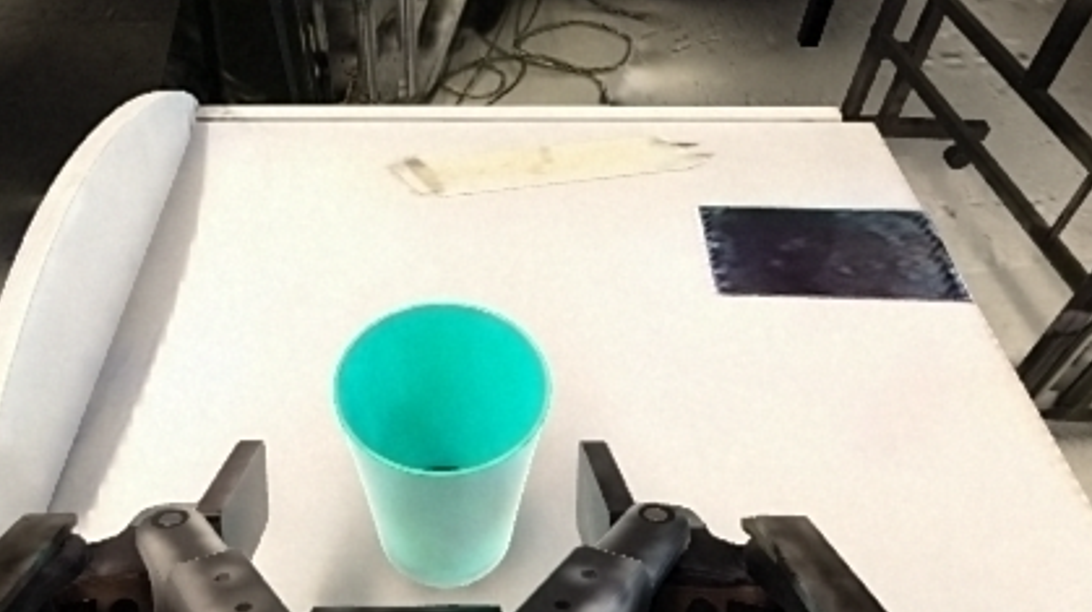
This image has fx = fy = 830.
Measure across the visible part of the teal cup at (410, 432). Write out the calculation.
Actual span ≈ 4.4 cm
Edge pixels: (336, 411), (528, 467)
Apparent span = √((528 - 336)² + (467 - 411)²) = 200 px
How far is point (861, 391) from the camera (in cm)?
26.5
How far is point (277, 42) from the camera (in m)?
1.66
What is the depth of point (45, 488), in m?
0.24
